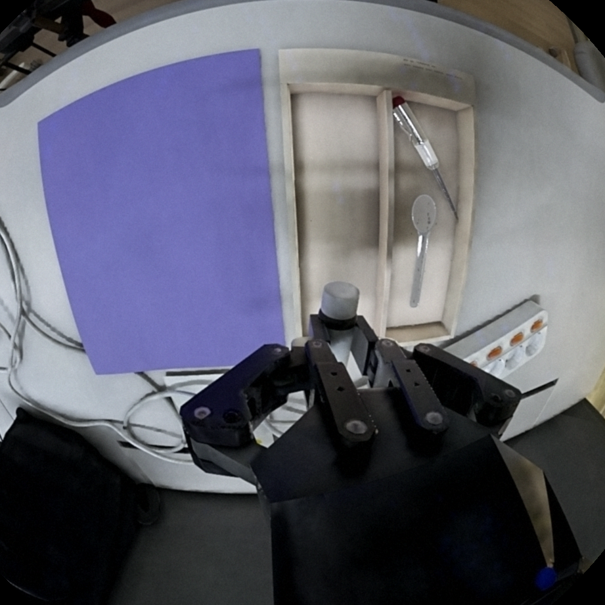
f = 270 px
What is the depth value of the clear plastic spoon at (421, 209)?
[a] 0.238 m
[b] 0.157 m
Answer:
[a] 0.238 m
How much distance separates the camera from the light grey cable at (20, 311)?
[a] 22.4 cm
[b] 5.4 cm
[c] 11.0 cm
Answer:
[a] 22.4 cm
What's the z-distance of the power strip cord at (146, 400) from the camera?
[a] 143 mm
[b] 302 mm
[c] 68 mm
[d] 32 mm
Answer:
[b] 302 mm
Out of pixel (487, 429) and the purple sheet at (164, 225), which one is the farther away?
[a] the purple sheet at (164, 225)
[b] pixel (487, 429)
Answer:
[a] the purple sheet at (164, 225)
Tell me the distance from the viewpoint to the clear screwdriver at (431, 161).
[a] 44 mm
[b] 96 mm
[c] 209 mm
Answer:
[c] 209 mm
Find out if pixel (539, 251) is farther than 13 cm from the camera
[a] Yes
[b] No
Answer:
[a] Yes
